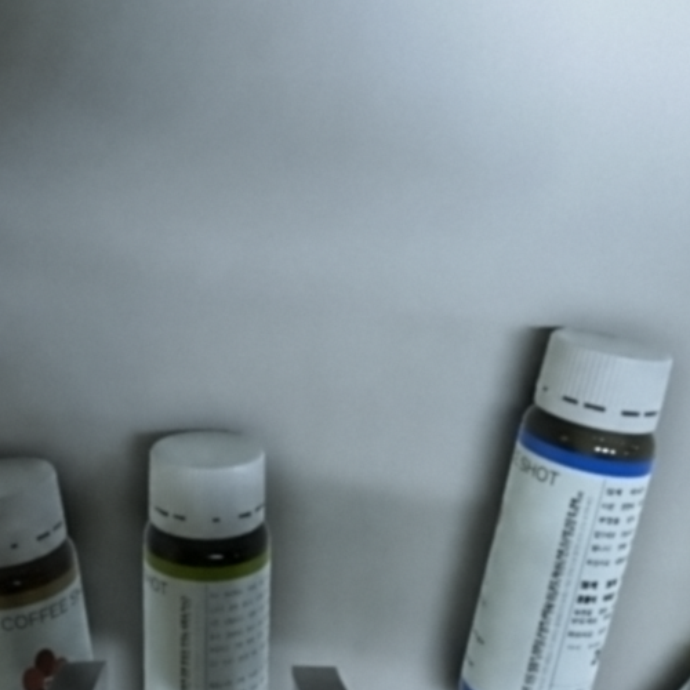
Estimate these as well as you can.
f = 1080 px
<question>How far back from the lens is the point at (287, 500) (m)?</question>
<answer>~0.22m</answer>
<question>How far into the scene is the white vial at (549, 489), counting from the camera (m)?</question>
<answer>~0.20m</answer>
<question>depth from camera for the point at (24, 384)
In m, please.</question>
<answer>~0.20m</answer>
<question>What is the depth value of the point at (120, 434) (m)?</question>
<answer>~0.21m</answer>
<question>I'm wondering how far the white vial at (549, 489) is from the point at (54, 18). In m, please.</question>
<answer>~0.12m</answer>
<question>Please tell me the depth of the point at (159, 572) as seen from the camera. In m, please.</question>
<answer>~0.20m</answer>
